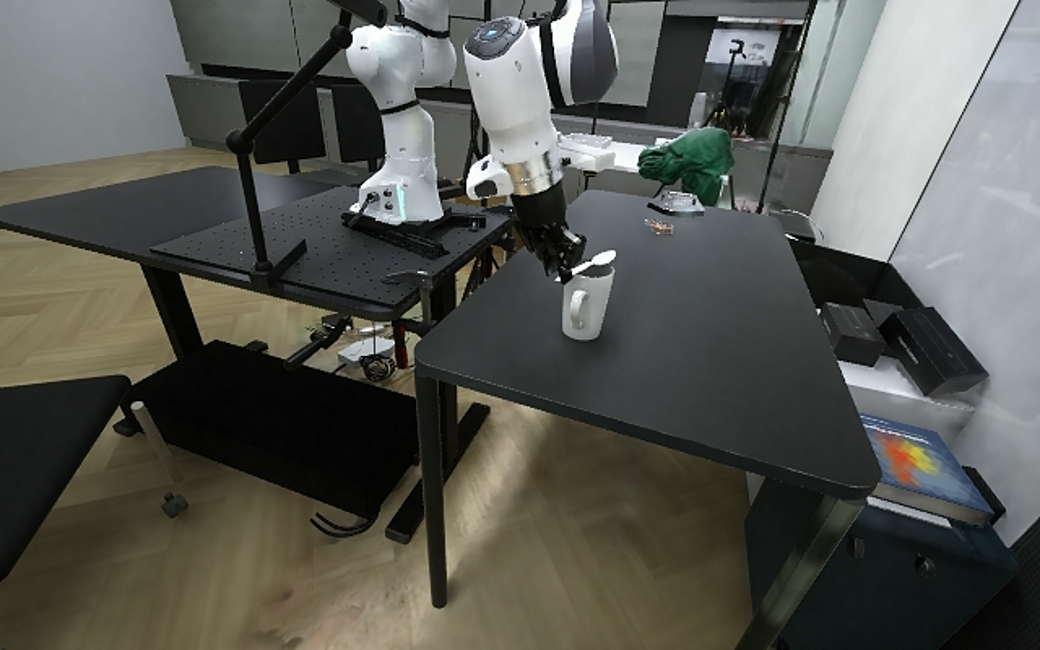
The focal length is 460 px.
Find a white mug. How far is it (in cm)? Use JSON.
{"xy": [580, 298], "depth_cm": 74.2}
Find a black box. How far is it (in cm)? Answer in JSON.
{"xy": [930, 363], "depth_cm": 105.7}
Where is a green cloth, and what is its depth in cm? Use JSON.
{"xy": [680, 156], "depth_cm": 227.3}
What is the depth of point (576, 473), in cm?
152.0
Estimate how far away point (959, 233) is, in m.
1.31
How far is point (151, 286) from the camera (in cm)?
153.4
